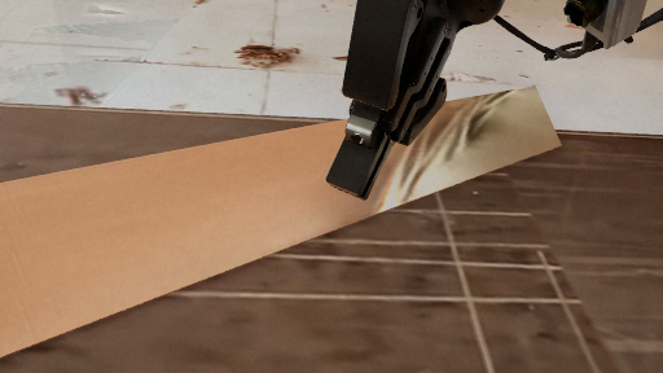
> How do the spot at (273, 198) and the spot at (152, 292) compare, which is closer to the camera?
a: the spot at (273, 198)
b: the spot at (152, 292)
b
> Is the spot at (197, 254) less than 21 cm out from the lens?
a: No
b: Yes
a
> need distance the spot at (308, 175) to the spot at (197, 254)
a: 4.6 cm
b: 9.6 cm
c: 20.3 cm
d: 2.2 cm
b
> Range to the spot at (18, 232)?
a: 52.8 cm
b: 88.0 cm
c: 146.9 cm
d: 31.6 cm
d
